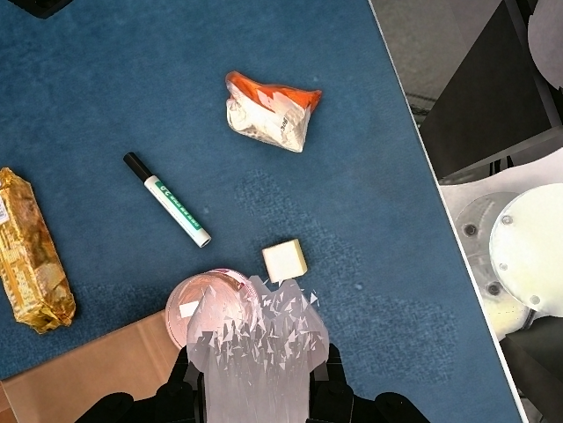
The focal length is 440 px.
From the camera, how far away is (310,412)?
0.159m

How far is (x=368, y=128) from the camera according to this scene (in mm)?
467

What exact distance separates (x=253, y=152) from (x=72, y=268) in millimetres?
261

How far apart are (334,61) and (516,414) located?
406 mm

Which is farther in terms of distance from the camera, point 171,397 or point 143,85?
point 143,85

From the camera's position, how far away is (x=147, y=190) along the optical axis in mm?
513

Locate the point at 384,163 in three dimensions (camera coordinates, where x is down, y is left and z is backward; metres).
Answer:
(-0.050, -0.109, -0.464)

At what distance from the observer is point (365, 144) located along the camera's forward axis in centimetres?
46.8

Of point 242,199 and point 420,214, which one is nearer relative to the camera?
point 420,214

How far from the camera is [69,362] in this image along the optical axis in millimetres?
307

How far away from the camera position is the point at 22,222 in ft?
1.654

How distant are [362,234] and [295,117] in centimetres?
14.1

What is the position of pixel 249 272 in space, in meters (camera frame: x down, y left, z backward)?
(0.068, 0.036, -0.490)

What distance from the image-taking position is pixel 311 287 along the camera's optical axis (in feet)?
1.566

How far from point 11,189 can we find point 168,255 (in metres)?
0.196

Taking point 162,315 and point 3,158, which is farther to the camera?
point 3,158

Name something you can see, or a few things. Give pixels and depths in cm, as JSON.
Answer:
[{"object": "gold snack pack", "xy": [38, 291], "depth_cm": 48.9}, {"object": "pale yellow cube", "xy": [288, 259], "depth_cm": 44.8}, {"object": "white marker", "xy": [184, 217], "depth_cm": 48.7}]

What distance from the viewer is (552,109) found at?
1.432 feet
